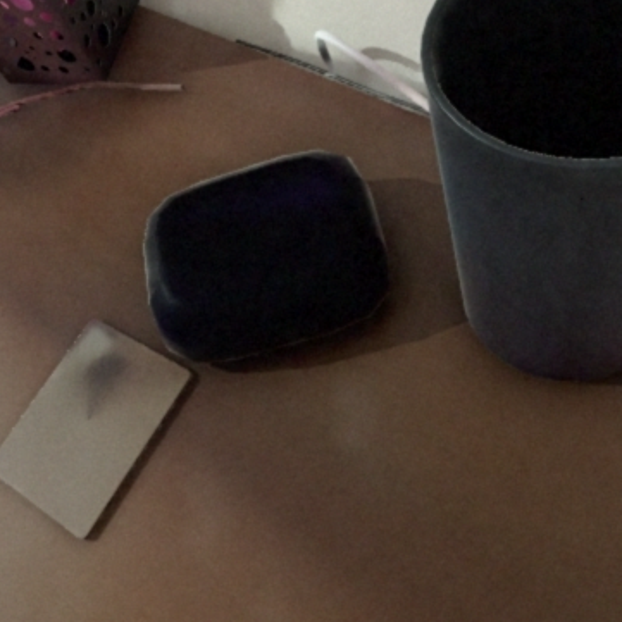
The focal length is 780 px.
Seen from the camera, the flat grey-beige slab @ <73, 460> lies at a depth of 0.342 m.
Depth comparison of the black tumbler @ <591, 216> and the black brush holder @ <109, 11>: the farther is the black brush holder.
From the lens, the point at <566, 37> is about 0.252 m away.
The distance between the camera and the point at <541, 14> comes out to 0.243 m.
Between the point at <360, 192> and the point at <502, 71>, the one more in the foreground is the point at <502, 71>.
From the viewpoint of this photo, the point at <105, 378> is 0.356 m away.
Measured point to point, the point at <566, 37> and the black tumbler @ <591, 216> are 0.083 m apart.
